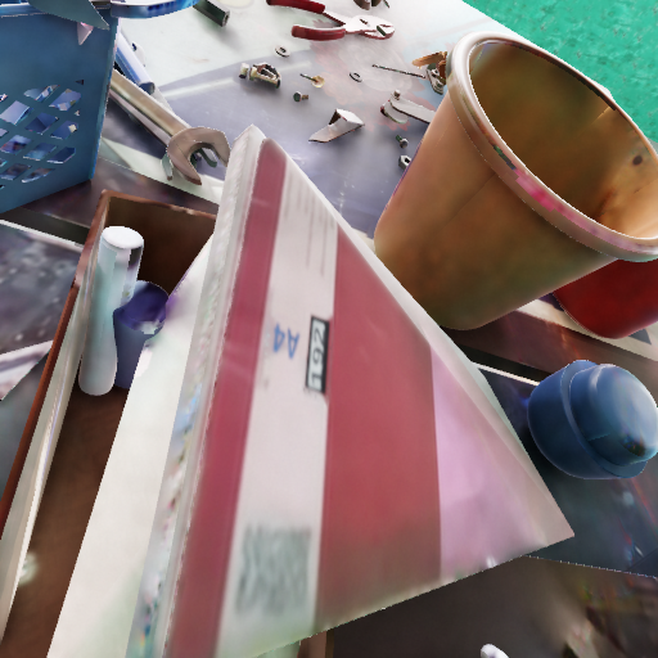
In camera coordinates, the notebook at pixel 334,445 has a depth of 157 mm.
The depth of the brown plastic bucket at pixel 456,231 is 286 mm.
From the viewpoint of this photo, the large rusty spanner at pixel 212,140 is 316 mm away.
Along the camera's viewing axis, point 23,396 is 232 mm out.
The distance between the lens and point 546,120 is 355 mm.
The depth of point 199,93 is 376 mm.
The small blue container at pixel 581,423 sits 317 mm from the camera.
